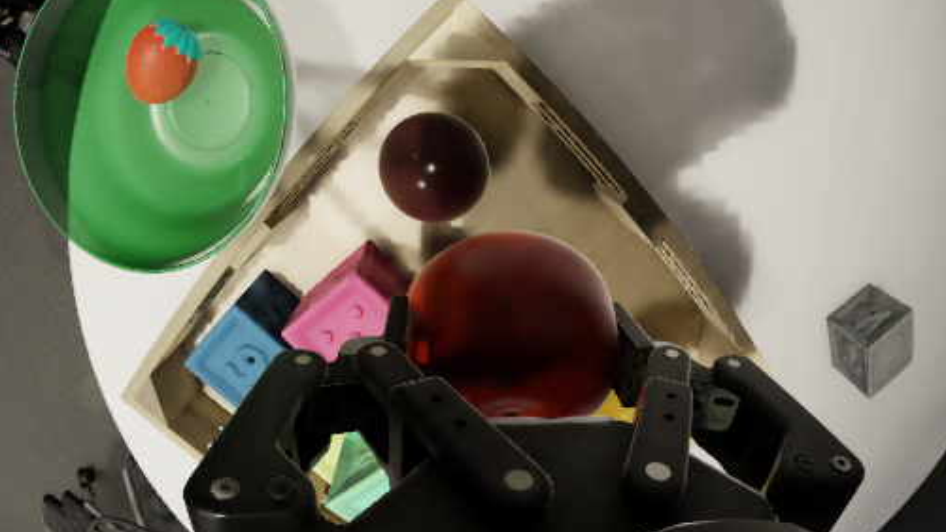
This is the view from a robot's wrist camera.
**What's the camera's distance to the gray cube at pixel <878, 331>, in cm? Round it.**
23cm

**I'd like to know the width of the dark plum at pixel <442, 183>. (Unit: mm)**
51mm

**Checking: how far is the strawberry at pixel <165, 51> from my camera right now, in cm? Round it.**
20cm

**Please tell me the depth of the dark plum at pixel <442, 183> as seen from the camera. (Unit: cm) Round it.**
21cm

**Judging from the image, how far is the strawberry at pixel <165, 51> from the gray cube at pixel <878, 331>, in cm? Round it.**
48cm

